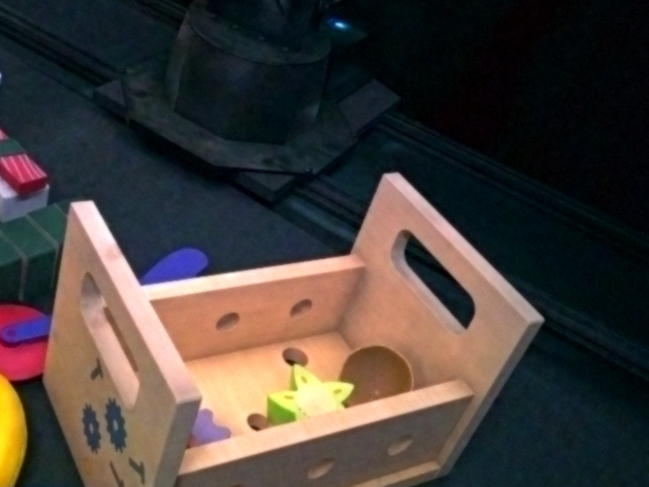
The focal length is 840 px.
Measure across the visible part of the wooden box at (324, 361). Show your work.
Physical size ≈ 25.1 cm
Endpoints: (45, 387), (530, 342)
Size in the image = √((530 - 45)² + (387 - 342)²) = 487 px
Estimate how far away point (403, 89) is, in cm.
83.9
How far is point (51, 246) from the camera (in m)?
0.52
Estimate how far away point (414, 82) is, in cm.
82.7
